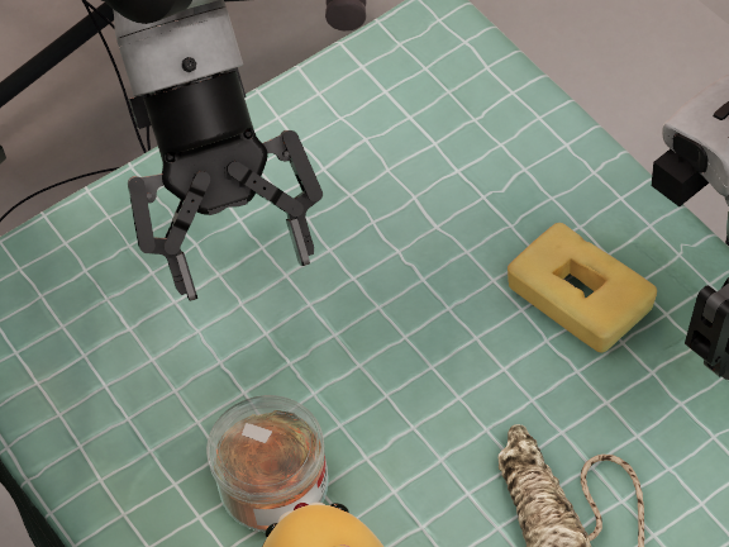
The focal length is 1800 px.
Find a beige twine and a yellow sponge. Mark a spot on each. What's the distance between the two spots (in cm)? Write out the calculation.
Beige twine: pixel (598, 514), depth ≈ 139.2 cm
Yellow sponge: pixel (548, 288), depth ≈ 148.8 cm
Gap in the image plane ≈ 17.8 cm
Depth gap = 148.8 - 139.2 = 9.6 cm
Total distance = √(gap in the image plane² + depth gap²) = √(17.8² + 9.6²) = 20.2 cm
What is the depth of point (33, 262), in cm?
158.8
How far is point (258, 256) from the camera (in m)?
1.571
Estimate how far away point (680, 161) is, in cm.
116.5
